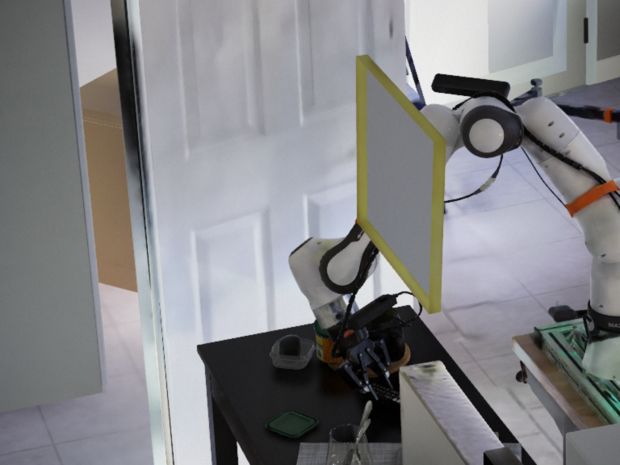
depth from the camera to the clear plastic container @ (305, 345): 4.6 meters
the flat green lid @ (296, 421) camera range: 4.4 meters
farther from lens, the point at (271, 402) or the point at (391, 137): the point at (271, 402)
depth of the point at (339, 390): 4.5 meters
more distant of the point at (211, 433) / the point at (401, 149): the point at (211, 433)
